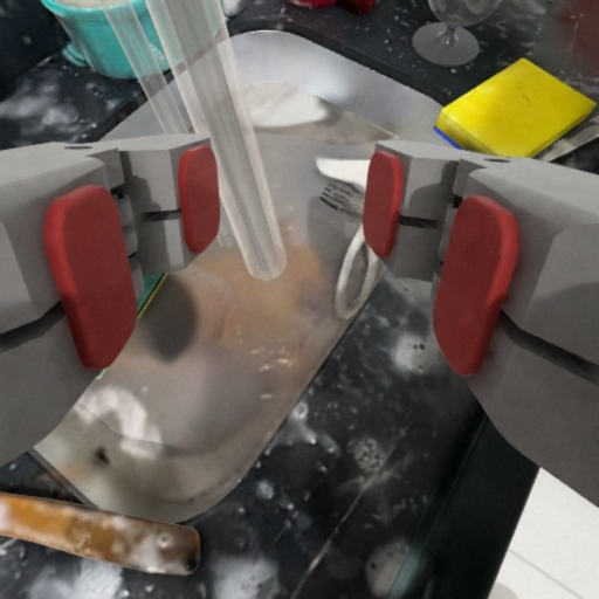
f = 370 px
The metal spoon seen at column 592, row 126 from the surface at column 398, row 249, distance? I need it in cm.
Somewhere around 32.9 cm.
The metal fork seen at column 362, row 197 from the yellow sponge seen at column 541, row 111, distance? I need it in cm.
Somewhere around 16.1 cm.
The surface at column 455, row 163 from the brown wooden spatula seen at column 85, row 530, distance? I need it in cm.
Somewhere around 24.1 cm.
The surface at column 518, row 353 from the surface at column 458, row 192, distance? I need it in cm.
Somewhere around 4.7 cm.
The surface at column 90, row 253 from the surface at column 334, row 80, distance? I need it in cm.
Somewhere around 41.1 cm.
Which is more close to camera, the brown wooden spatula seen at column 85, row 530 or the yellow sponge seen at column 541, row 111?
The brown wooden spatula is nearer.
